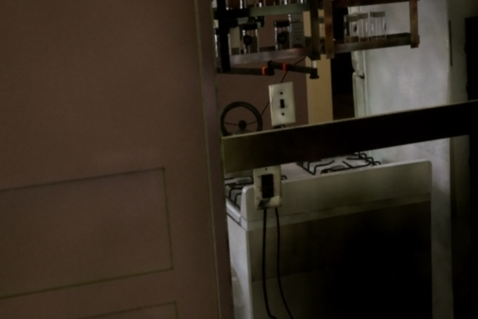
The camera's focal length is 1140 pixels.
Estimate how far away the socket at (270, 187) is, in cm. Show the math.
Real size ≈ 8.1 cm
Endpoints: (254, 188), (281, 187)
Size in pixels = √((281 − 254)² + (188 − 187)²) = 27 px
Depth = focal length × real size ÷ size in pixels = 1140 × 8.1 ÷ 27 = 342.0 cm
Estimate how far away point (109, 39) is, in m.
2.862
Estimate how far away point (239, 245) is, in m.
3.436
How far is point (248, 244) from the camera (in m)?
3.367
